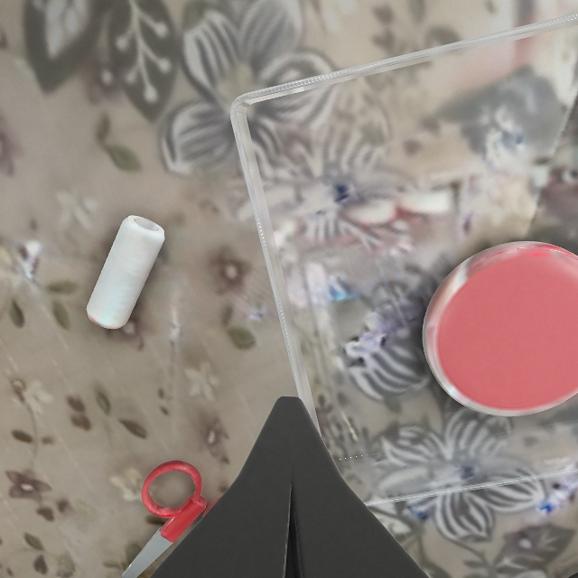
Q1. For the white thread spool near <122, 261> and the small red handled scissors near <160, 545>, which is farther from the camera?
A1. The small red handled scissors.

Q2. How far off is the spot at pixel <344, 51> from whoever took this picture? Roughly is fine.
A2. 5in.

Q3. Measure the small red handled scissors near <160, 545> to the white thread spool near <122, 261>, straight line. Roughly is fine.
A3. 4in.

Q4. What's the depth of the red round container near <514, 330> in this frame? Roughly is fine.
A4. 5in.

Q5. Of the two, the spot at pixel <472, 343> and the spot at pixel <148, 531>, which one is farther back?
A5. The spot at pixel <148, 531>.

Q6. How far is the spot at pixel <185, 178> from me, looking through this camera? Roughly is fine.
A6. 5in.

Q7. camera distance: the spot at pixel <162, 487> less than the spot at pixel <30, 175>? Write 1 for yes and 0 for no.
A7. 0

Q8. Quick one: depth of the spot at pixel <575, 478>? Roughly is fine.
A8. 6in.

